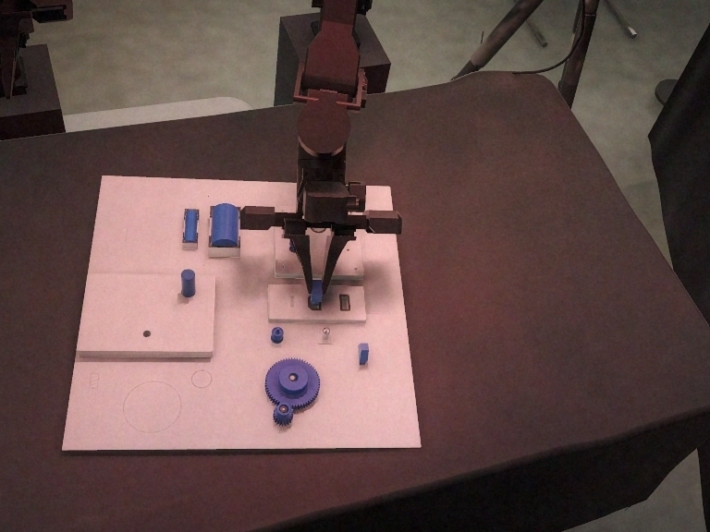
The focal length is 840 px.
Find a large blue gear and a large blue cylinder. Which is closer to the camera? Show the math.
Large blue gear: at (308, 382), depth ≈ 94.8 cm
Large blue cylinder: at (221, 215), depth ≈ 104.3 cm
Comparison: 94.8 < 104.3
Closer to the camera: large blue gear
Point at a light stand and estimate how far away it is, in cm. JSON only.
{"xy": [514, 18], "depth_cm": 141.3}
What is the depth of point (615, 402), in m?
1.002
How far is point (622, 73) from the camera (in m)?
2.570
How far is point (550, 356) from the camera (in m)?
1.031
